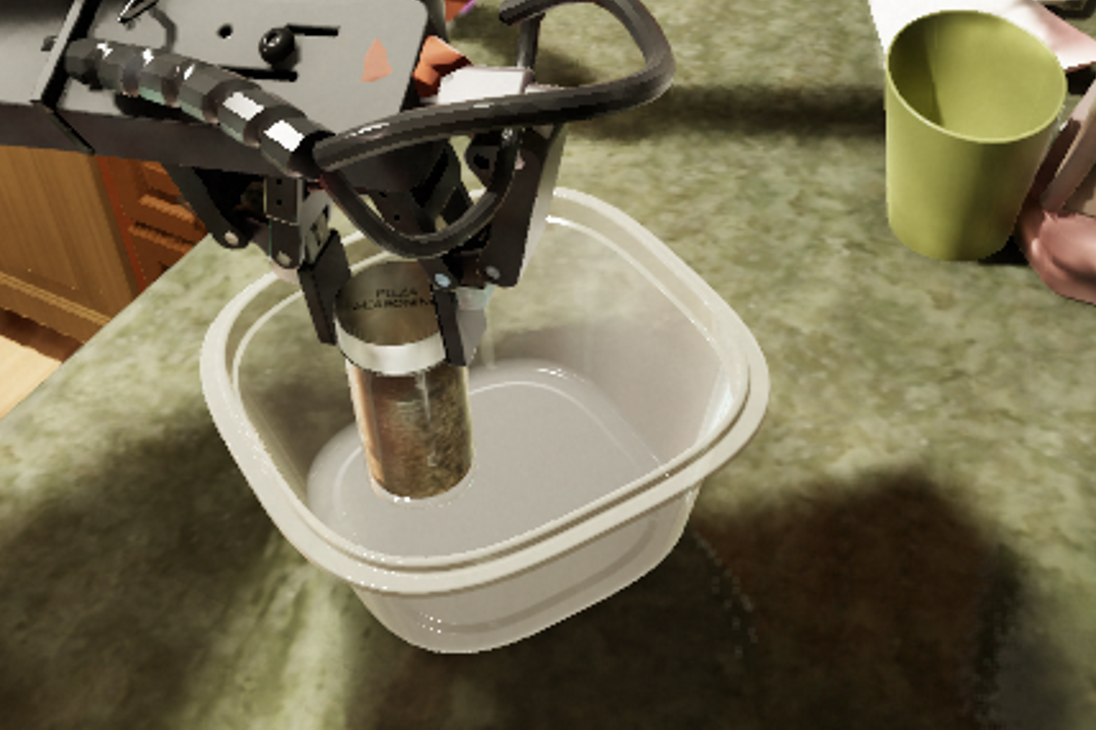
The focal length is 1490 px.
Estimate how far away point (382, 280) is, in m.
0.509
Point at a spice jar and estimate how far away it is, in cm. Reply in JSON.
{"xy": [398, 439], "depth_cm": 51.7}
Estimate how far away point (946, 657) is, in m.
0.535
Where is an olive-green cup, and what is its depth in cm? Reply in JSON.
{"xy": [976, 70], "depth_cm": 69.6}
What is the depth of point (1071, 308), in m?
0.658
